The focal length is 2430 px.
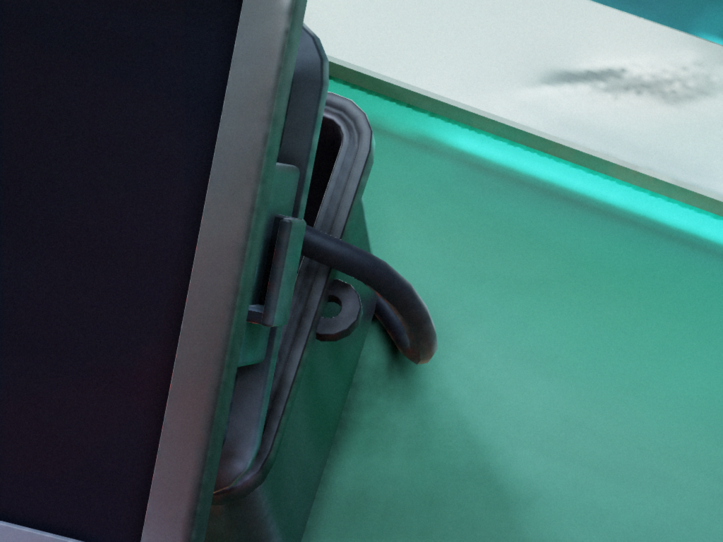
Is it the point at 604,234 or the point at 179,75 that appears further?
the point at 604,234

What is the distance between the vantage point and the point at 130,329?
16.83 inches

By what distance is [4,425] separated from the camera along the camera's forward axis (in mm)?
434

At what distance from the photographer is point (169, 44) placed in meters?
0.425

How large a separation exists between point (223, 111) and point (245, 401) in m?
0.081

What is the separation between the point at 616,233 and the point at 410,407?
68 mm

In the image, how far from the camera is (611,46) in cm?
61.5

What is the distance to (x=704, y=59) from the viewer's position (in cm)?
61.1

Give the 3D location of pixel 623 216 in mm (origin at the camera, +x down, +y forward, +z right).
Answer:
(-14, 602, 65)

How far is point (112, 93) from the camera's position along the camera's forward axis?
42.8 cm

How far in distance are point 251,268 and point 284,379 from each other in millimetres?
82

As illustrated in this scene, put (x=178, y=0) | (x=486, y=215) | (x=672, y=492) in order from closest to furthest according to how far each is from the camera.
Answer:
(x=178, y=0), (x=672, y=492), (x=486, y=215)

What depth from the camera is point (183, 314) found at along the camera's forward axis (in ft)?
1.394

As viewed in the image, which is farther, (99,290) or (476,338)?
(476,338)

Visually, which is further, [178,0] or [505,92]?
[505,92]

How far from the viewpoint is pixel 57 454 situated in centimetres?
43.1

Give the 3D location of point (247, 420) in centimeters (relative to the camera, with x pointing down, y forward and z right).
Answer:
(3.0, 48.3, -2.3)

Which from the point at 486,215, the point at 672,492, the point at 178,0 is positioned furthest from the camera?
the point at 486,215

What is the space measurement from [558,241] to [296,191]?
13.6cm

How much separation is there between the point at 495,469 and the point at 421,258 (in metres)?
0.060

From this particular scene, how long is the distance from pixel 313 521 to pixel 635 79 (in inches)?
5.48

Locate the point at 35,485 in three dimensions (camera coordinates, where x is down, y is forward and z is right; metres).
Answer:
(0.038, 0.433, -0.058)

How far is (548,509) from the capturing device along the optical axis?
56.8cm
